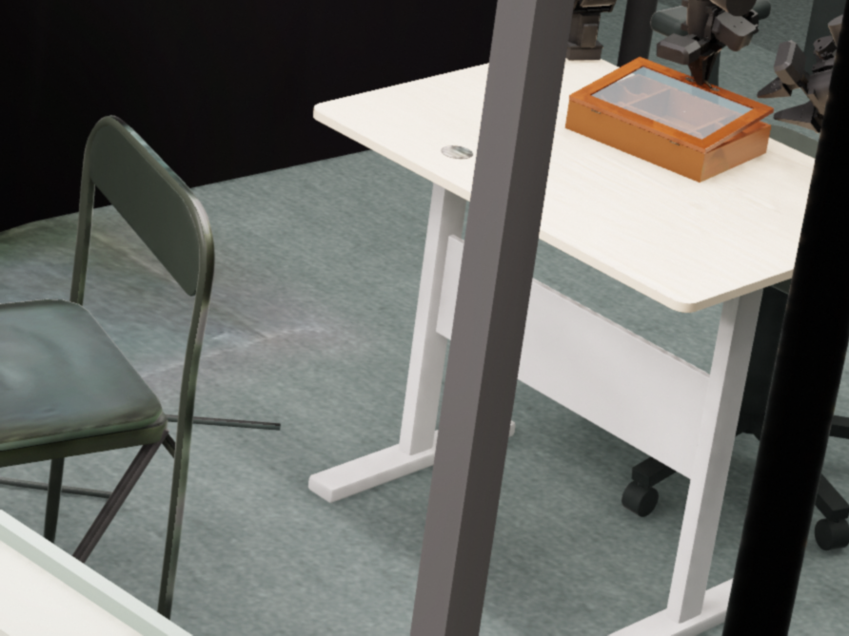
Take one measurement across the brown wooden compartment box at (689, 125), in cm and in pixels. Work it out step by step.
True size ≈ 29.8 cm
Endpoints: (587, 84), (761, 155)
Apparent size = √((761 − 587)² + (155 − 84)²) = 188 px
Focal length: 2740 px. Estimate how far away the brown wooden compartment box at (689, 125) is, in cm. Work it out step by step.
Distance = focal length × true size / apparent size = 2740 × 29.8 / 188 = 434.3 cm
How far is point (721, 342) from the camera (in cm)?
409.3
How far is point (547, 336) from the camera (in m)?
4.39
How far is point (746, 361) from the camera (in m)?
4.13
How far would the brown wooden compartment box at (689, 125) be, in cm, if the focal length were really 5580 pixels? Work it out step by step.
Distance = focal length × true size / apparent size = 5580 × 29.8 / 188 = 884.5 cm
